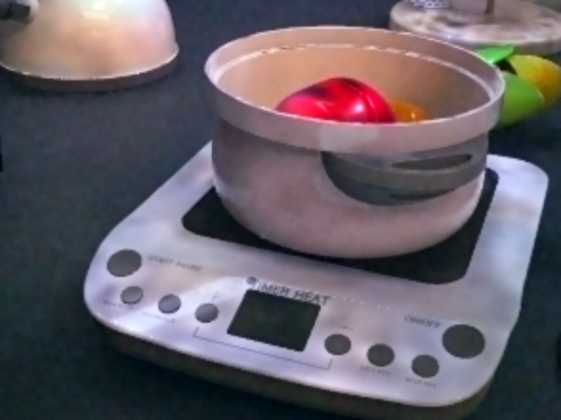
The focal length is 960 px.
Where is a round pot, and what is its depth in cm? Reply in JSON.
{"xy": [430, 172], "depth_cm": 31.3}
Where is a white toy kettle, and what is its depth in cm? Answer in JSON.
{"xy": [35, 44], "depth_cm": 60.2}
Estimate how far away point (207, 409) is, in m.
0.332
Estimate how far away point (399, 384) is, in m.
0.307
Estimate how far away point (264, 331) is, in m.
0.327
